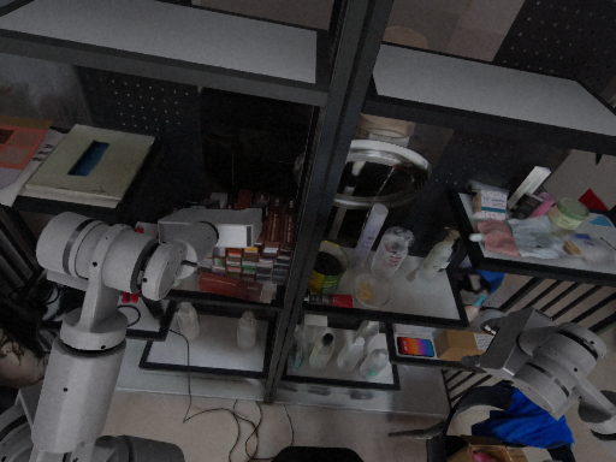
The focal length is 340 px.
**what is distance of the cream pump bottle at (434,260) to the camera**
112.7 centimetres

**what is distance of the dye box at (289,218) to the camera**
99.5 centimetres

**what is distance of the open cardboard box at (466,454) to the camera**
122.8 centimetres

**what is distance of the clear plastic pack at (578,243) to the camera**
92.6 centimetres

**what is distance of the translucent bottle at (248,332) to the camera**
143.5 centimetres

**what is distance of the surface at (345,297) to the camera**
107.6 centimetres

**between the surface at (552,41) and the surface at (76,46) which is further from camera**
The surface at (552,41)

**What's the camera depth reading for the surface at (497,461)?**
123.3 centimetres

